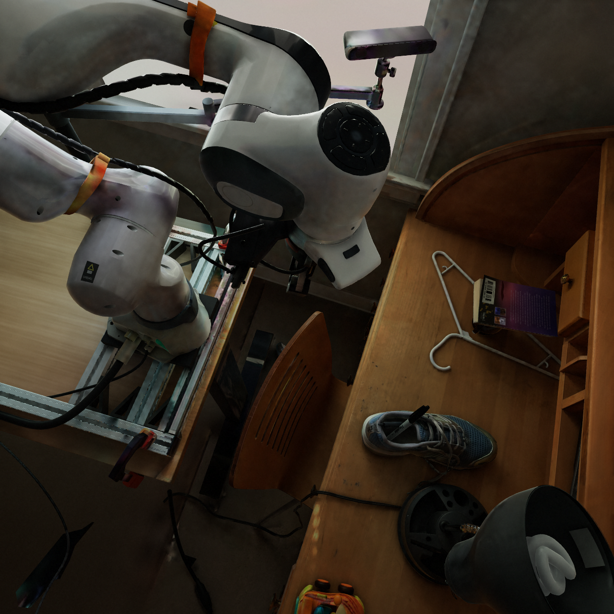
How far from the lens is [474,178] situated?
1006mm

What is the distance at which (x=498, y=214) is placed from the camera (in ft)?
3.52

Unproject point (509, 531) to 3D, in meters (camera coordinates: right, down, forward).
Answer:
(0.181, 0.201, 0.398)

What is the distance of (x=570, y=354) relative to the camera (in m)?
0.85

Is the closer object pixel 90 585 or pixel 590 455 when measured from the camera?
pixel 590 455

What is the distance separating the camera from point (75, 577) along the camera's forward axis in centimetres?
143.1

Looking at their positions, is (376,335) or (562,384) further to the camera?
(376,335)

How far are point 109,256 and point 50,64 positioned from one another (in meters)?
0.28

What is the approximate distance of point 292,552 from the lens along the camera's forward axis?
147.2 cm

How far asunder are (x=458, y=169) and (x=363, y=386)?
532 millimetres

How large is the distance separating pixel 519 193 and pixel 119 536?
158.0 centimetres

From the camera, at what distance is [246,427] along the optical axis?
888 millimetres

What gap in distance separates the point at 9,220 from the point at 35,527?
1.03 meters

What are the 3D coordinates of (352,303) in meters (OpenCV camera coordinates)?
(0.190, -0.013, 1.863)

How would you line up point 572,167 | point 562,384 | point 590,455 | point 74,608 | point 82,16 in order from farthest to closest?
point 74,608 > point 572,167 > point 562,384 > point 590,455 > point 82,16

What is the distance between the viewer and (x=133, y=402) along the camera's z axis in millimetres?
919

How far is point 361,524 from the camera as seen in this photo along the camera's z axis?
2.814 ft
